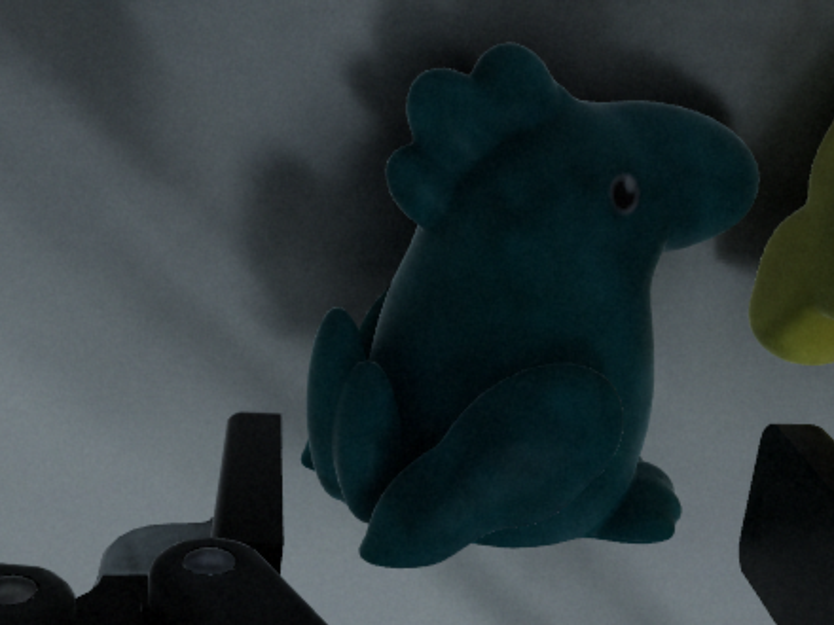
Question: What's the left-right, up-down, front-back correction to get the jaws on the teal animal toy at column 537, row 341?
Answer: right: 0.5 centimetres, up: 1.4 centimetres and forward: 1.0 centimetres

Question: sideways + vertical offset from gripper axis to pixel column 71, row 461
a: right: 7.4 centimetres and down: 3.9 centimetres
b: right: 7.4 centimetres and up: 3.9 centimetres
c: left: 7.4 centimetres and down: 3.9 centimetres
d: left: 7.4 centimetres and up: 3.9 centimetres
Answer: c: left: 7.4 centimetres and down: 3.9 centimetres

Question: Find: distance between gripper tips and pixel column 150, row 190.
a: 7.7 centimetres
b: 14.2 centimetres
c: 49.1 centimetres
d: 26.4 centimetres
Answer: a: 7.7 centimetres

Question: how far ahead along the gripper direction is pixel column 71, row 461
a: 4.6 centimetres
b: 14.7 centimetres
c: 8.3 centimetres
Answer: c: 8.3 centimetres

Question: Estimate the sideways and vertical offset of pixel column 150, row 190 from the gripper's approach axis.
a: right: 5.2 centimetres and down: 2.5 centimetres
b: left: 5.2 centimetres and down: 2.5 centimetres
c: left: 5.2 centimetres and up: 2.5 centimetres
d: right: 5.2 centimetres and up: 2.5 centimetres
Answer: c: left: 5.2 centimetres and up: 2.5 centimetres

